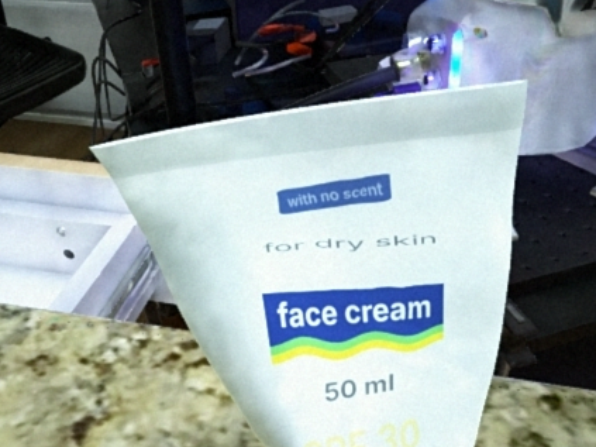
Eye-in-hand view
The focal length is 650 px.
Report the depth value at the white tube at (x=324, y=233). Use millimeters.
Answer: 101mm
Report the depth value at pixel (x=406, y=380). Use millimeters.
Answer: 112mm
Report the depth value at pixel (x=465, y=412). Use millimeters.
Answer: 118mm
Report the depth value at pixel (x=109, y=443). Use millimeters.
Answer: 232mm
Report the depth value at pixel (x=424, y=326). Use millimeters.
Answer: 108mm
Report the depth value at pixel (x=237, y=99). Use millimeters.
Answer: 710mm
